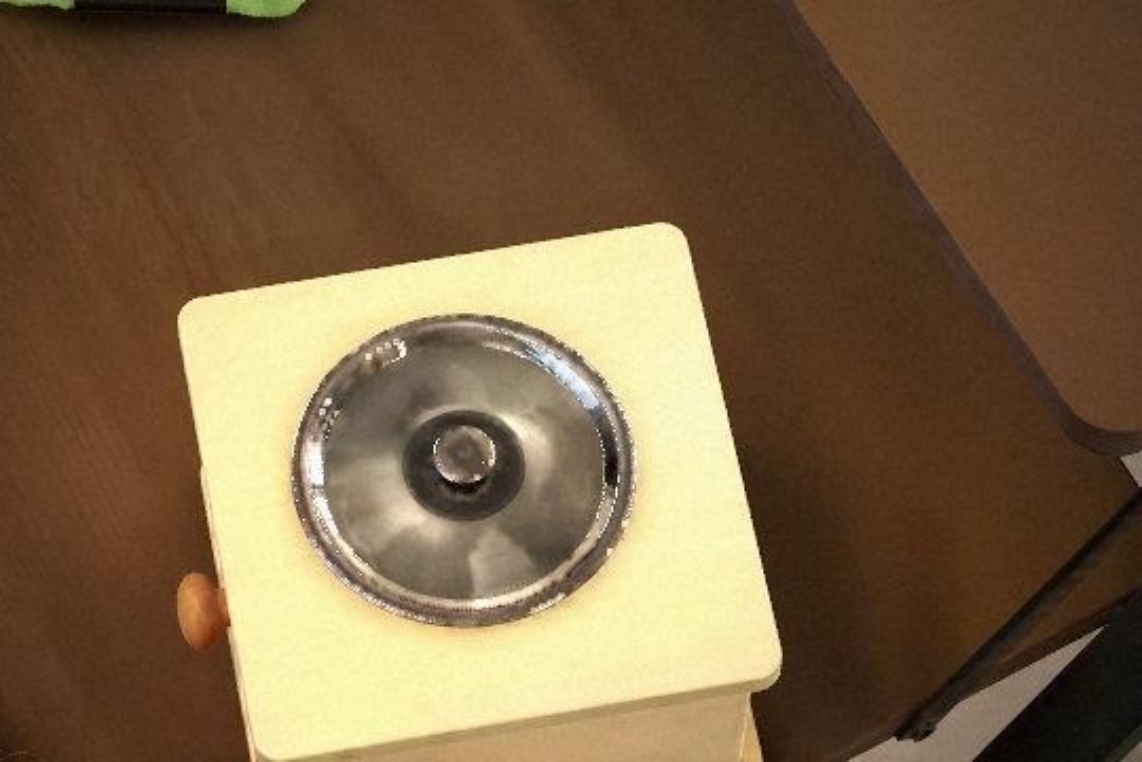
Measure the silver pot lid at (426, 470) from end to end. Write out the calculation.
True size: about 9.9 cm
Endpoints: (290, 470), (636, 470)
Size in pixels = 636 - 290 = 346 px
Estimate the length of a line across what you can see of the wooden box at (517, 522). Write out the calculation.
True size: about 16.9 cm
Endpoints: (186, 576), (744, 486)
Size in pixels = sqrt((744 - 186)^2 + (576 - 486)^2) = 565 px
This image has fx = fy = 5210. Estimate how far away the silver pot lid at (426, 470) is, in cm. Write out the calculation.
Depth = focal length * true size / size in pixels = 5210 * 9.9 / 346 = 149.1 cm
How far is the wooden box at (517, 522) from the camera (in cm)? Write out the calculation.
Depth = focal length * true size / size in pixels = 5210 * 16.9 / 565 = 155.8 cm
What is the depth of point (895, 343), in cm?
163.0
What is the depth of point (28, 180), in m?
1.655
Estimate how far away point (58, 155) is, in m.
1.659
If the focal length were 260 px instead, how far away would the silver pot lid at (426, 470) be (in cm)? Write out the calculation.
Depth = focal length * true size / size in pixels = 260 * 9.9 / 346 = 7.4 cm
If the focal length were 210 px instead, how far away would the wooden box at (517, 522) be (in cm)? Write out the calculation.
Depth = focal length * true size / size in pixels = 210 * 16.9 / 565 = 6.3 cm
